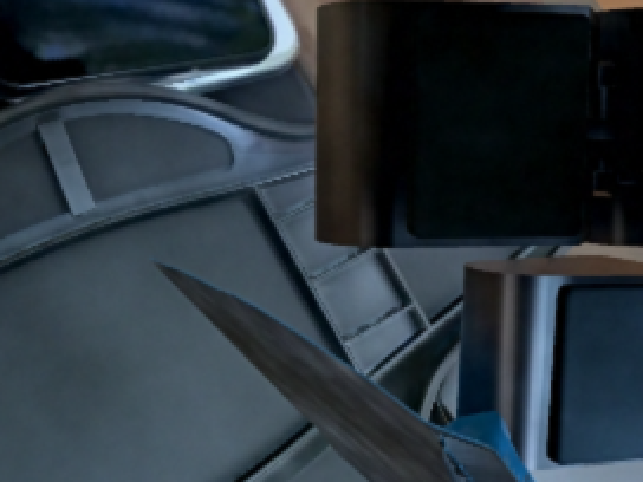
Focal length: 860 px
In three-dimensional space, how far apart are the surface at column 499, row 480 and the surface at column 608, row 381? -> 18 mm
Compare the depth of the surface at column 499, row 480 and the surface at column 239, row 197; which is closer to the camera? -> the surface at column 499, row 480
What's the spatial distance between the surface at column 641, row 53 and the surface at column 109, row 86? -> 223 mm
